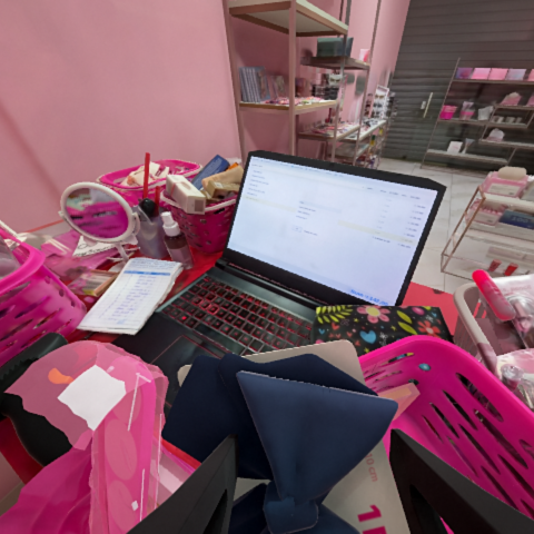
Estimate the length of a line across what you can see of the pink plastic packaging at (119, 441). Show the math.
Physical size ≈ 11.2 cm
Edge pixels: (62, 346), (156, 501)
Apparent size = sqrt((156 - 62)^2 + (501 - 346)^2) = 181 px
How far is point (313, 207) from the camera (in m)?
0.415
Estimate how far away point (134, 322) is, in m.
0.362
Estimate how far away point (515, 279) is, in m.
0.288
